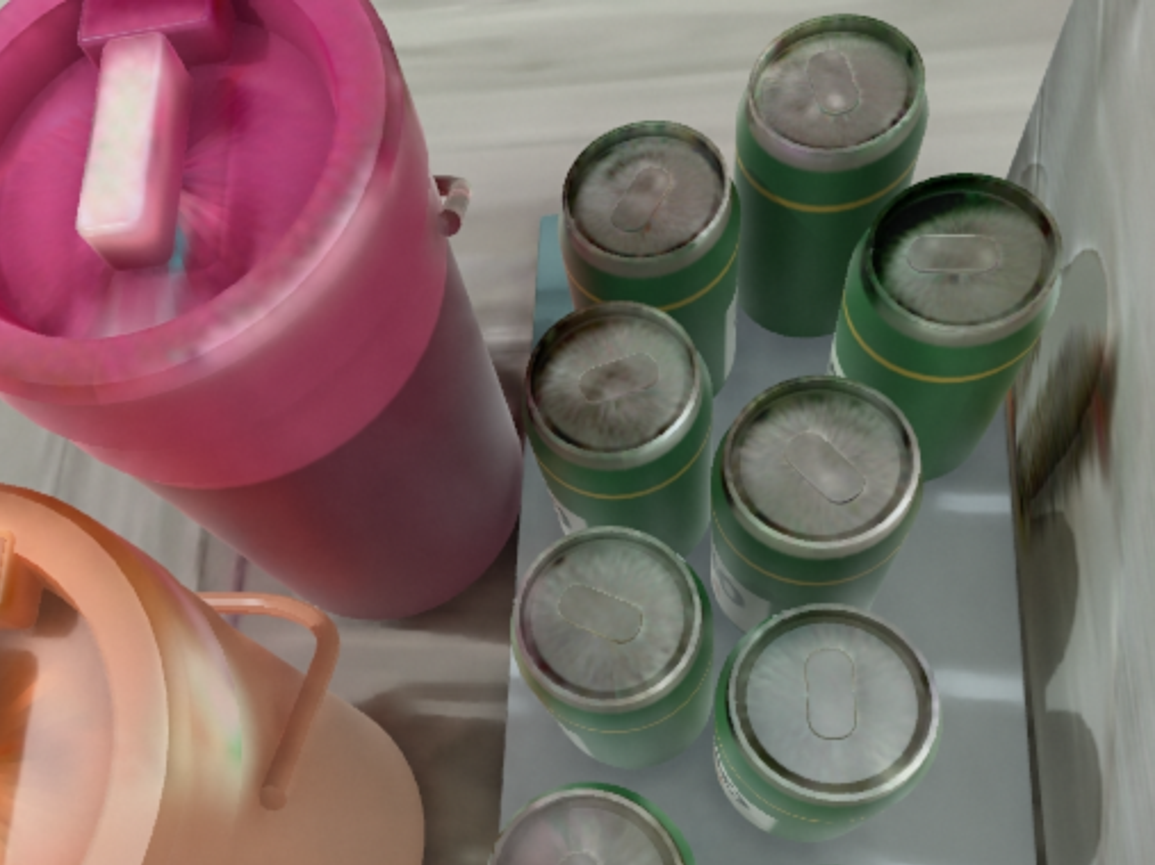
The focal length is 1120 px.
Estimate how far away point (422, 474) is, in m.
0.36
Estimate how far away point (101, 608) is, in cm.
23.7
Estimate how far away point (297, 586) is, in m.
0.43
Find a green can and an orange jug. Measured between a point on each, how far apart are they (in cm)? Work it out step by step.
Green can: at (784, 734), depth ≈ 29.0 cm
Orange jug: at (44, 784), depth ≈ 24.3 cm
Difference in the image plane ≈ 17.6 cm
Depth difference = 29.0 − 24.3 = 4.7 cm
Total distance = √(difference in the image plane² + depth difference²) = √(17.6² + 4.7²) = 18.2 cm
